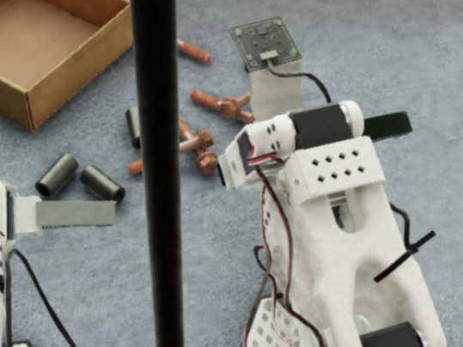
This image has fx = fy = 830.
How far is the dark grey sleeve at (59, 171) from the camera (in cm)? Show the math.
Actual size: about 4.0 cm
Edges: (40, 194), (73, 157)
Size in pixels = sqrt((73 - 40)^2 + (194 - 157)^2) = 50 px
Distance = focal length * actual size / size in pixels = 830 * 4.0 / 50 = 66.4 cm
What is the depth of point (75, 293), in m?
0.612
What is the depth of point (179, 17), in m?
0.827
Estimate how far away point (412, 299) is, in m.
0.453
